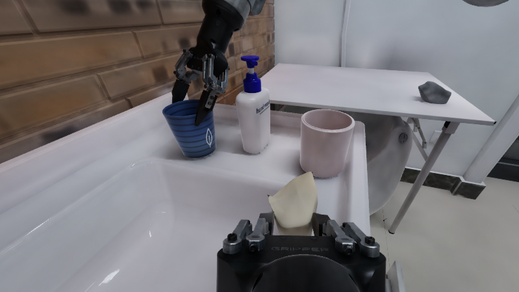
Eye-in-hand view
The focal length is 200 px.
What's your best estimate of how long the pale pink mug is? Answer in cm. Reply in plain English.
A ruler laid along the pale pink mug would read about 11.7 centimetres.
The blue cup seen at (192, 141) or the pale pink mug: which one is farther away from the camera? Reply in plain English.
Of the blue cup seen at (192, 141) and the pale pink mug, the one farther from the camera is the blue cup.
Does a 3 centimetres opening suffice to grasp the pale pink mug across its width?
no
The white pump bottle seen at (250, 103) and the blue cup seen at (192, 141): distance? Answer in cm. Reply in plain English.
The direct distance between the white pump bottle seen at (250, 103) and the blue cup seen at (192, 141) works out to 12.3 centimetres.
